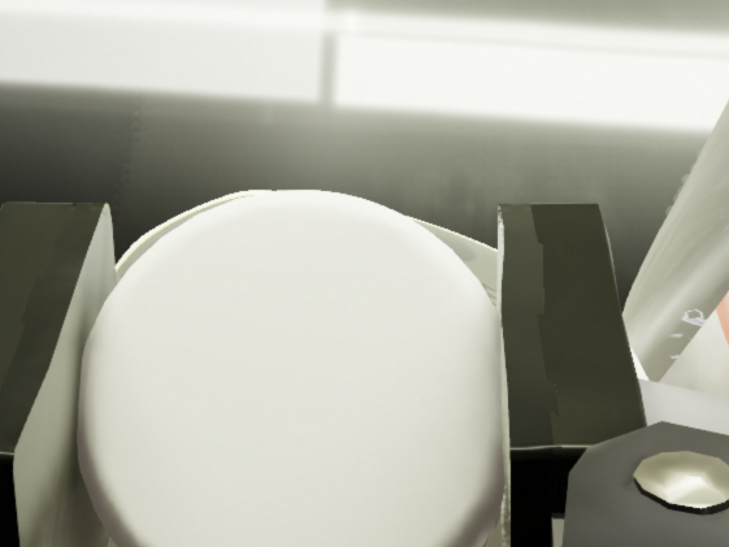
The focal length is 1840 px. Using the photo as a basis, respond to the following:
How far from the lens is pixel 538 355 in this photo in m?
0.10

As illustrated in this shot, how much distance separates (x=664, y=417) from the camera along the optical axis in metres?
0.10

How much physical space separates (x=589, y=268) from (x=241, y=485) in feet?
0.08

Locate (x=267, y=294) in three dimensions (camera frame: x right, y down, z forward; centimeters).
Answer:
(-0.6, 0.1, 11.8)

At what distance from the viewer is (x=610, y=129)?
37.6 cm

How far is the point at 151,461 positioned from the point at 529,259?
0.089 ft

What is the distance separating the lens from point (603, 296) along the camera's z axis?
0.370ft

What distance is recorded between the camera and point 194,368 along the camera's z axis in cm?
11.7

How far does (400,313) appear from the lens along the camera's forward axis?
4.62 inches

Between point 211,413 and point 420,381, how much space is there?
13 millimetres

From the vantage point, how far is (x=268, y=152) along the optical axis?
376mm

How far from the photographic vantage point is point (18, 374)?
0.10 metres

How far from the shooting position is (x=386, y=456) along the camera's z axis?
11.5 centimetres

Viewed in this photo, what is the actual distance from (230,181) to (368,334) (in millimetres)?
260

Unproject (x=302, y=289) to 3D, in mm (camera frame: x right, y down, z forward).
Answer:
(-4, 1, 118)

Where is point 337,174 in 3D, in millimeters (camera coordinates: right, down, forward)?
(-6, -20, 375)

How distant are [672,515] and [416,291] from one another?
3.6cm
